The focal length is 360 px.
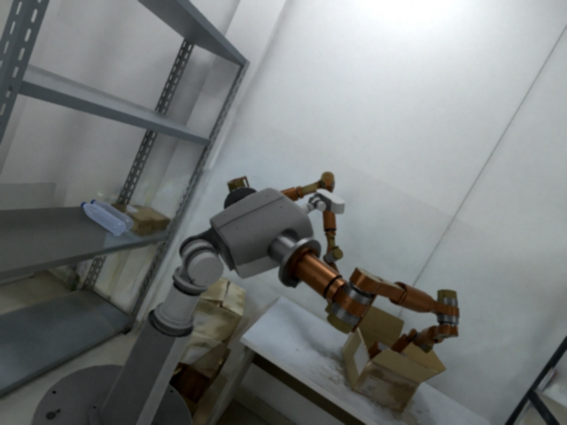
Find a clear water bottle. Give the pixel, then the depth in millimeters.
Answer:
[95,209], 1814 millimeters

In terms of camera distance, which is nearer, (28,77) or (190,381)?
(28,77)

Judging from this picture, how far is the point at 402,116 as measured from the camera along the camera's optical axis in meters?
1.821

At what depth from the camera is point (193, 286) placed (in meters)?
1.134

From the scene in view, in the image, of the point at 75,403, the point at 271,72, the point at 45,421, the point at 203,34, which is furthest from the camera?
the point at 271,72

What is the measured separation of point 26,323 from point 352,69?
2.124 metres

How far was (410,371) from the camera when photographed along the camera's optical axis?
139.9 centimetres

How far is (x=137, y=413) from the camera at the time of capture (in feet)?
3.921

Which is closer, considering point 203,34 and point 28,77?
point 28,77

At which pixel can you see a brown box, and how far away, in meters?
(146, 220), 1.980 meters

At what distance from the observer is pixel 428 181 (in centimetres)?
180.4

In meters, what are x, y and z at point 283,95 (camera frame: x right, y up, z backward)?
(-0.002, 0.651, -1.979)

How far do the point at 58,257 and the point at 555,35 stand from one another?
92.54 inches

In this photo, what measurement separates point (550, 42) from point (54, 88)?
80.09 inches

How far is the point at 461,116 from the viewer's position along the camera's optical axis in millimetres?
1751

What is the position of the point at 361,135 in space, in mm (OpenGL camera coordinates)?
(408, 408, -1879)

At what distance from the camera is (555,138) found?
1652 mm

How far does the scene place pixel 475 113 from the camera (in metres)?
1.734

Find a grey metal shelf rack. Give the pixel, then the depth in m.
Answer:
(42,337), 1.775 m

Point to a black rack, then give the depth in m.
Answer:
[539, 401], 1.577 m

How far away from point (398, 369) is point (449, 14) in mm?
1662
